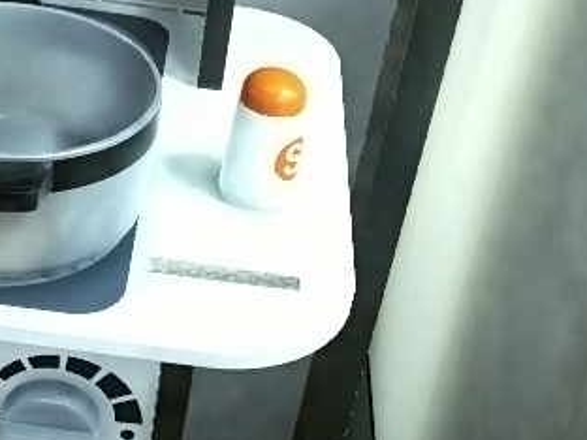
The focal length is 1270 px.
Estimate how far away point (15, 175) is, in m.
0.44
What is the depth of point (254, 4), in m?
0.95
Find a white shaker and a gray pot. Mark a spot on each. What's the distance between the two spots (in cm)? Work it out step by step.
White shaker: at (273, 111), depth ≈ 52.3 cm
Gray pot: at (63, 115), depth ≈ 56.8 cm
Offset in the image plane ≈ 9.2 cm
Depth offset = 56.8 − 52.3 = 4.5 cm
Straight-line distance = √(offset in the image plane² + depth offset²) = √(9.2² + 4.5²) = 10.2 cm
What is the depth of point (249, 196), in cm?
54.5
